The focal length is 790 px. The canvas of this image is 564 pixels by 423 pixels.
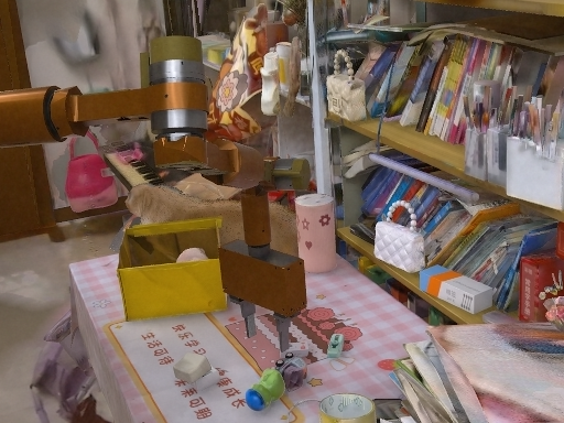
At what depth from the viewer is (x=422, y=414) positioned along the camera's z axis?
3.564 ft

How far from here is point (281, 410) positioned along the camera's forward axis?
126.3cm

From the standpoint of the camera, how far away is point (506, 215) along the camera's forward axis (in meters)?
1.457

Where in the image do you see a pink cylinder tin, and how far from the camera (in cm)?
[313, 257], 172.7 cm

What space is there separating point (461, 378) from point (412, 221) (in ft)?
1.788

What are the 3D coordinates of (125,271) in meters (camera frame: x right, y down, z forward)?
(-0.310, 0.118, 1.551)

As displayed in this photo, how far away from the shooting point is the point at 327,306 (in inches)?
62.63

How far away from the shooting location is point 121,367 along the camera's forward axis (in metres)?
1.424

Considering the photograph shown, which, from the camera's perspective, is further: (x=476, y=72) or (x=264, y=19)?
(x=264, y=19)

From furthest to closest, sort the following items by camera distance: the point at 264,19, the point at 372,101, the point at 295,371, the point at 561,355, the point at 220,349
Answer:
the point at 264,19 → the point at 372,101 → the point at 220,349 → the point at 295,371 → the point at 561,355

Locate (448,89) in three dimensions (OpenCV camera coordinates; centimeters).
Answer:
(30.8, -22.4, 144.9)

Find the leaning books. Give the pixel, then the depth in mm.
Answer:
(478, 230), 1457 mm

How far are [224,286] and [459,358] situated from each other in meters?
0.409

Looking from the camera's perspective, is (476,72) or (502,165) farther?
(476,72)

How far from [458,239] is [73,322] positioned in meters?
0.993

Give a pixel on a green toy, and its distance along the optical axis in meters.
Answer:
(259,392), 1.247 meters

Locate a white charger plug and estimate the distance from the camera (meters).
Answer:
(209, 378), 1.337 meters

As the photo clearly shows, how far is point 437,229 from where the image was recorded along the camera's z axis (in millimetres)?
1578

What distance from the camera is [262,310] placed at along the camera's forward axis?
1.597 meters

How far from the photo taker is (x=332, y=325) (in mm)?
1516

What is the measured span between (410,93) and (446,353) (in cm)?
63.4

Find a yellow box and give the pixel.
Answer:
[158, 286]
